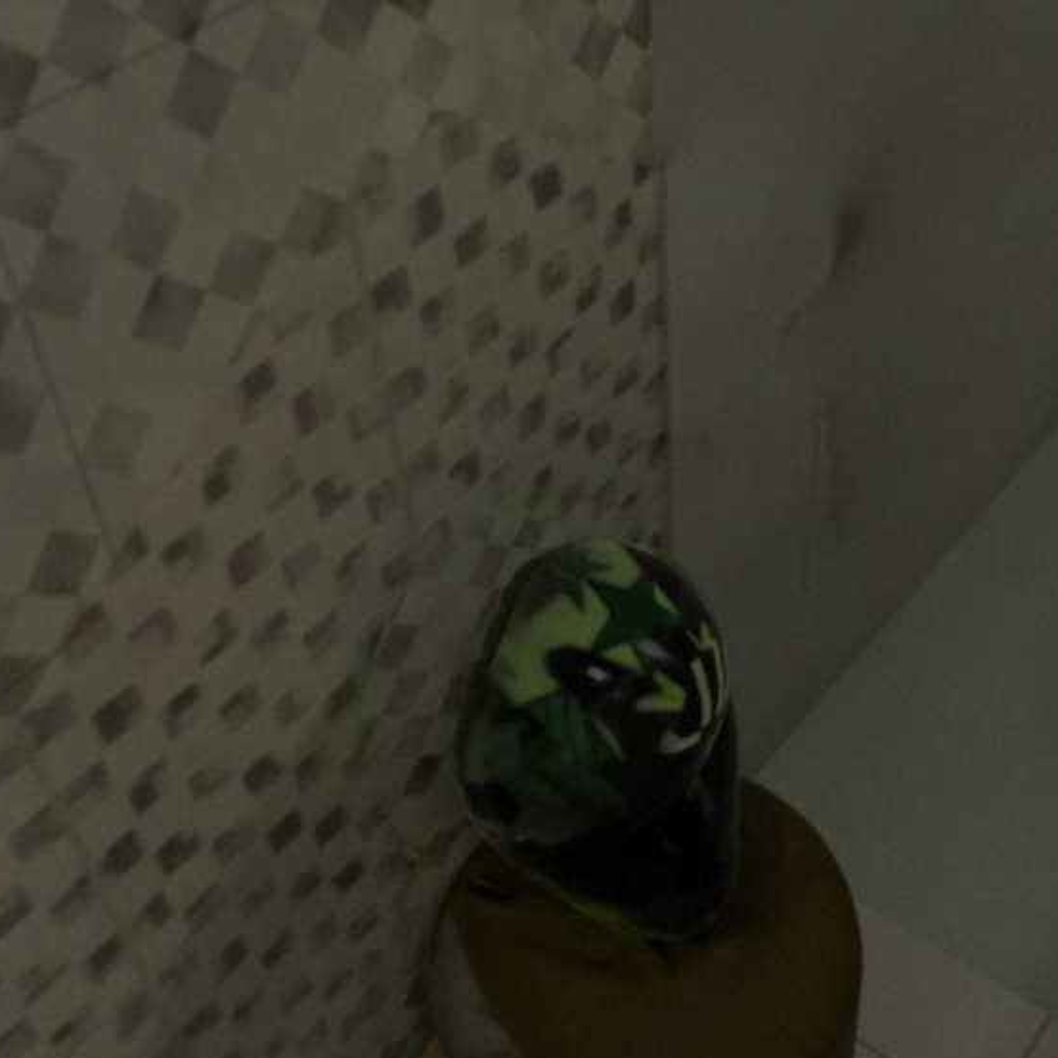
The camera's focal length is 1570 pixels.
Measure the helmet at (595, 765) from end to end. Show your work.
Actual size ≈ 28.9 cm
Edges: (593, 918), (598, 541)
Size in the image = √((598 − 593)² + (918 − 541)²) = 377 px
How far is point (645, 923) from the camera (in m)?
1.199
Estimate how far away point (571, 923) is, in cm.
131.9
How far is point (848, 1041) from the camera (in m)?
1.319
